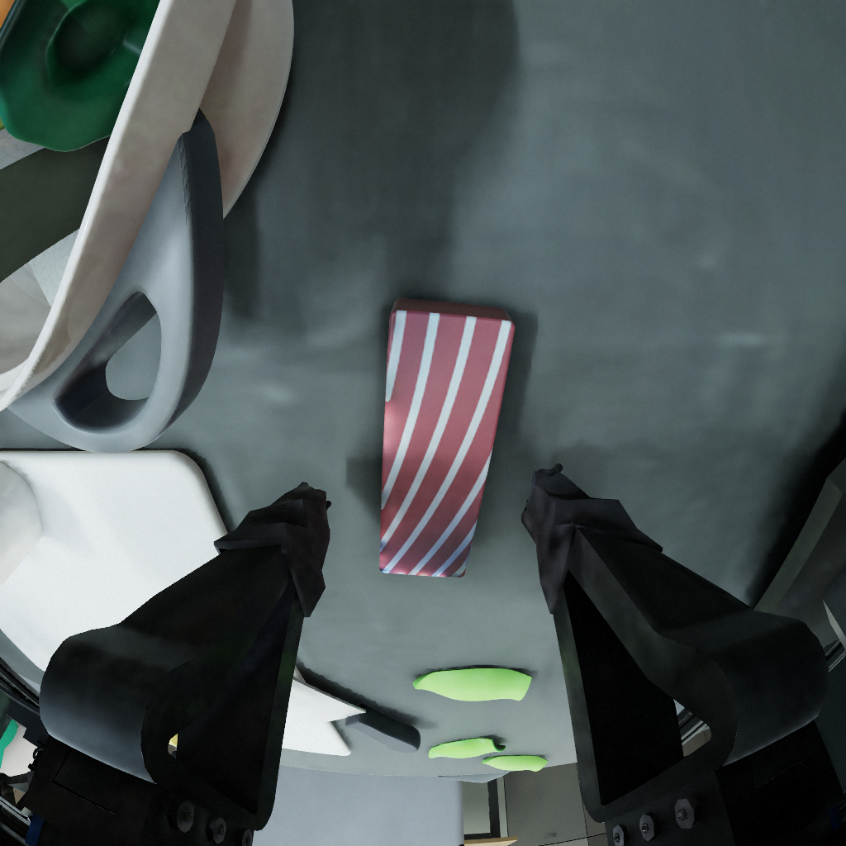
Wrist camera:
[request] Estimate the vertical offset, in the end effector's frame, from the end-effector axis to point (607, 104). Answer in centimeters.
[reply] Up by 9.6 cm
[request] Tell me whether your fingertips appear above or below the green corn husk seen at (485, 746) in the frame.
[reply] Above
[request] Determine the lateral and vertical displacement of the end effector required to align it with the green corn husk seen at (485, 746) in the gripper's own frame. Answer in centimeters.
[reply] Right by 4.1 cm, then down by 23.1 cm
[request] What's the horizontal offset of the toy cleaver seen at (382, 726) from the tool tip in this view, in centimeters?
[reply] Left by 2.3 cm
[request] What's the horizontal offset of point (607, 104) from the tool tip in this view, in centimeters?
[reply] Right by 3.9 cm
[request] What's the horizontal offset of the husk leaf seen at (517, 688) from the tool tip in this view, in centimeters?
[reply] Right by 4.4 cm
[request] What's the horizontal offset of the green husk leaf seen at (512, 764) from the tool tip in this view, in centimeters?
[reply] Right by 7.1 cm
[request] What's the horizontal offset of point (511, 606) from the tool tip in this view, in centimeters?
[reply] Right by 3.3 cm
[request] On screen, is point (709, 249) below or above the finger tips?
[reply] Above
